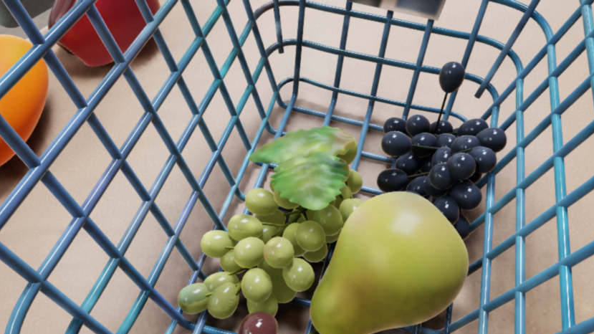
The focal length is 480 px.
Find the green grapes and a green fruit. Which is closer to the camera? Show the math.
Green grapes: pixel (306, 167), depth ≈ 26.0 cm
Green fruit: pixel (420, 261), depth ≈ 22.1 cm
Compare the depths: 22.1 < 26.0
Closer: green fruit
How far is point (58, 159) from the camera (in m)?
0.324
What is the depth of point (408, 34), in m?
0.438
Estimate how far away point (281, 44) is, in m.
0.347
